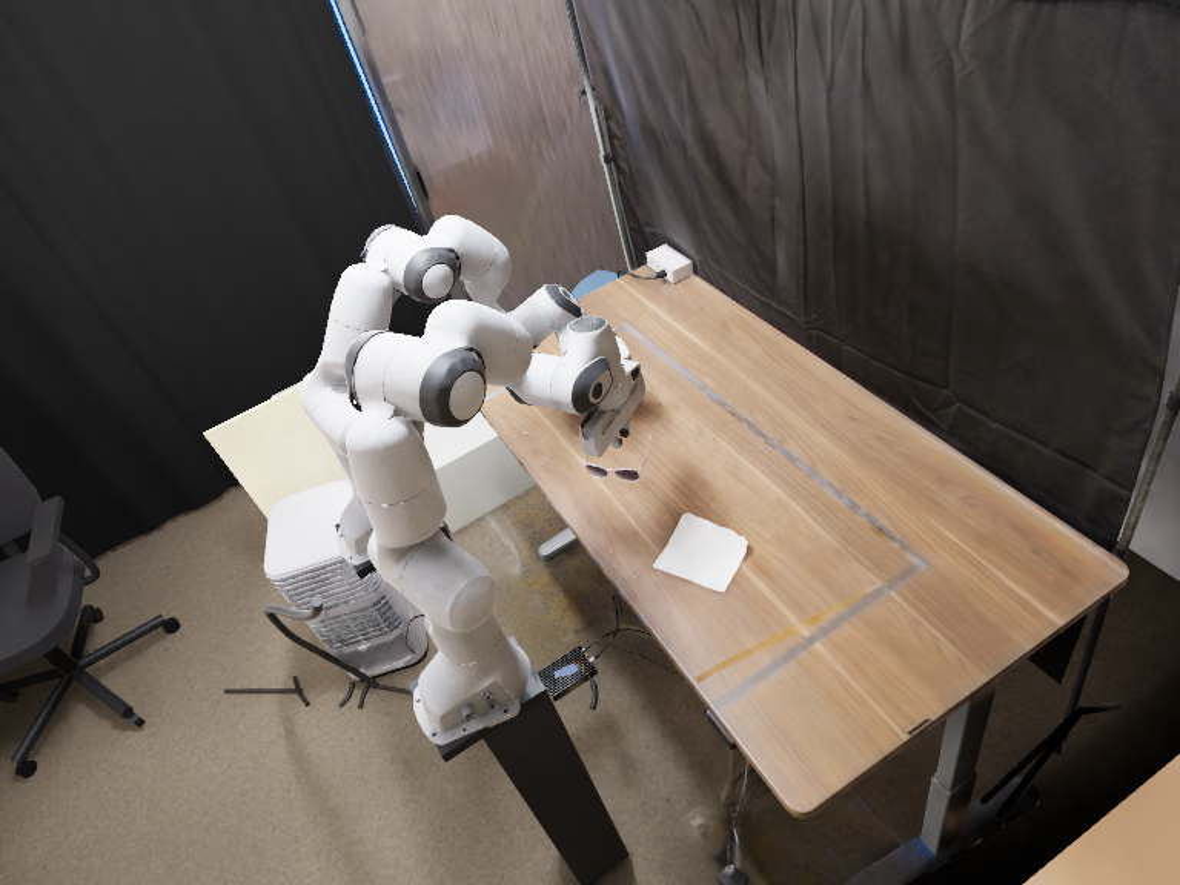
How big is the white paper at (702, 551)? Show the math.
Physical span ≈ 15.2 cm
Edges: (669, 539), (738, 566)
Apparent span = √((738 − 669)² + (566 − 539)²) = 74 px
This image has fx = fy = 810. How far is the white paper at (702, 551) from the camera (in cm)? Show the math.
Depth = focal length × physical span ÷ apparent span = 810 × 15.2 ÷ 74 = 166.4 cm
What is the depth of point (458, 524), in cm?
298.8
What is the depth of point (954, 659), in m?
1.35
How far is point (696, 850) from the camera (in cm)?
204.7
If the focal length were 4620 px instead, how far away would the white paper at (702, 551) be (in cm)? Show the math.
Depth = focal length × physical span ÷ apparent span = 4620 × 15.2 ÷ 74 = 949.0 cm
